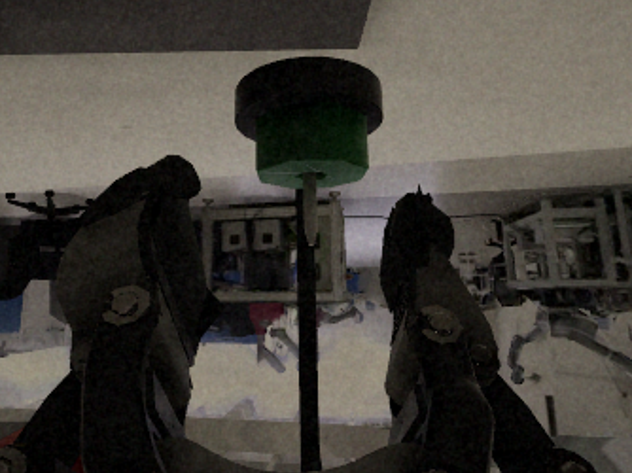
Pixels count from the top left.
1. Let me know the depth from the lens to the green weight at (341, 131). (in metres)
0.132 metres.
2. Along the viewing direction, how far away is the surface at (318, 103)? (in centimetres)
13.1 centimetres.
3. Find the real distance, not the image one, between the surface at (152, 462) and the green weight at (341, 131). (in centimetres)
10.5 centimetres.
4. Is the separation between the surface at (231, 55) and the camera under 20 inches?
Yes.
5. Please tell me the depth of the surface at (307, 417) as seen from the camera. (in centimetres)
21.5 centimetres.
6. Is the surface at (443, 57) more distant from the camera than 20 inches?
No.
